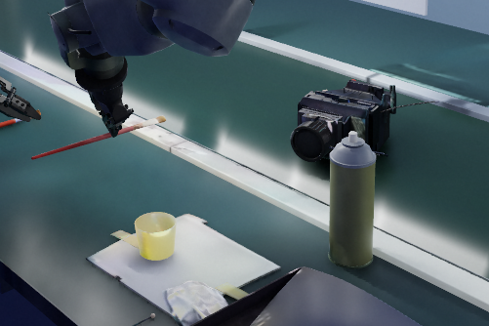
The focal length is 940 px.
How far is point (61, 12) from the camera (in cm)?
126.7
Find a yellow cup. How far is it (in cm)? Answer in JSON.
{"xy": [154, 237], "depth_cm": 134.3}
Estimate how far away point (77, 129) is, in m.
1.831
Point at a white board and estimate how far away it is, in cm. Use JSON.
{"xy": [224, 254], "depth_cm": 137.2}
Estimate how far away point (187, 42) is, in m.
0.948
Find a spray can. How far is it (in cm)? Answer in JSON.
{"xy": [346, 202], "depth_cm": 129.8}
